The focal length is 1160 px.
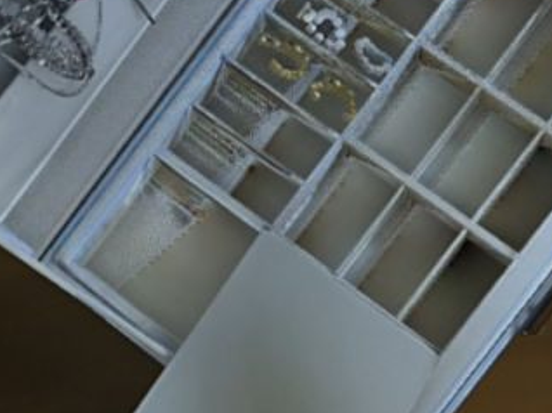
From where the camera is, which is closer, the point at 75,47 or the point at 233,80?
the point at 75,47

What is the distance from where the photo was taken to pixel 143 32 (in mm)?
496

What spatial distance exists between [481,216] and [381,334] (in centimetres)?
7.0

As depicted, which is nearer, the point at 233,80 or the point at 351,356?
the point at 351,356

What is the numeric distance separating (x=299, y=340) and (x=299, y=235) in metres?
0.056

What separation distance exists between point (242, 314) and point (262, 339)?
1.3cm

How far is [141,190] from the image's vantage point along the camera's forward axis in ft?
1.654

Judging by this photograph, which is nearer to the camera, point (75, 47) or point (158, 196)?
point (75, 47)

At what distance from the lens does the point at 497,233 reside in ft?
1.606

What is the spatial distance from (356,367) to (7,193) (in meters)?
0.159

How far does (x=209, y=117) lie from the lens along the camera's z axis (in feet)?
1.597

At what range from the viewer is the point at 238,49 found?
49.9 cm

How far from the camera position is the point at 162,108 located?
0.488 m

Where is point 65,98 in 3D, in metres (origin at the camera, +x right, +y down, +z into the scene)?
(-0.084, -0.044, 0.463)

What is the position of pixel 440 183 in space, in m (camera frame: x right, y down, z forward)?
(0.068, -0.009, 0.495)

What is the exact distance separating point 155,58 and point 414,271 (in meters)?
0.140

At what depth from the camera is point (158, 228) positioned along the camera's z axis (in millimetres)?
501

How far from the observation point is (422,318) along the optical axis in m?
0.486

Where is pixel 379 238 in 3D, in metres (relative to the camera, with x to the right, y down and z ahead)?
(0.043, 0.014, 0.493)

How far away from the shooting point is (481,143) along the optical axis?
497 mm

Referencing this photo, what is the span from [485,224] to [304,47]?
0.106 m
